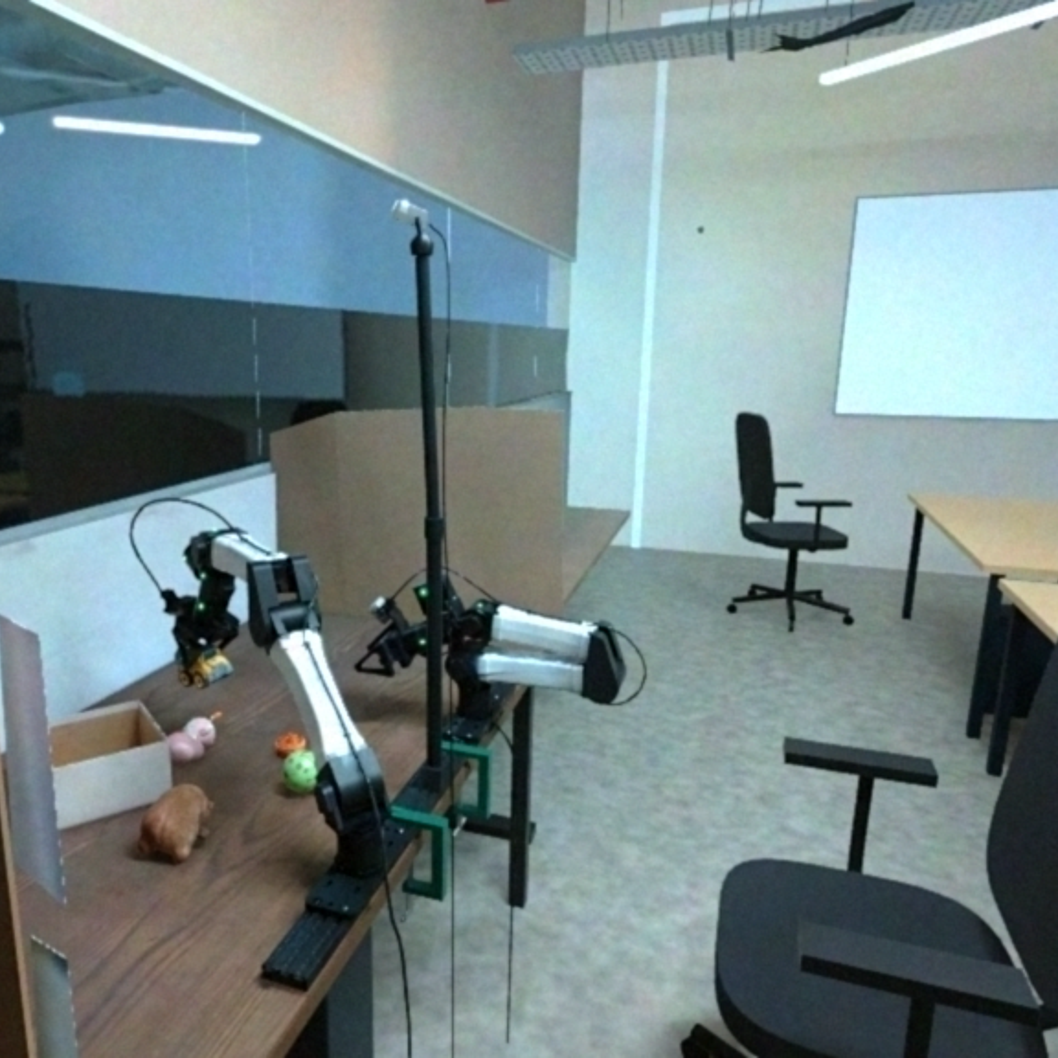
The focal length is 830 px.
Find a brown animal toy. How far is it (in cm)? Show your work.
Pixel: (184, 801)
Edge pixels: (167, 853), (188, 784)
Size in pixels = sqrt((188 - 167)^2 + (853 - 784)^2) = 72 px
True size: about 9.8 cm
Depth = focal length * true size / size in pixels = 830 * 9.8 / 72 = 113.0 cm
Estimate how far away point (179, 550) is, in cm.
190.6
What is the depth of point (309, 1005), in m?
0.936
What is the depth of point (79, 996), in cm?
93.4
